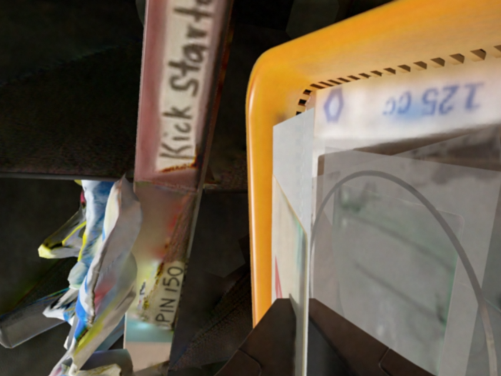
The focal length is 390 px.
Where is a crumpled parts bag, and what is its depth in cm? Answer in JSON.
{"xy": [97, 301], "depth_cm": 21.0}
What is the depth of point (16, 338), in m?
0.301
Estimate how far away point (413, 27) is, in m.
0.125
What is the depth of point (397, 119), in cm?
17.3
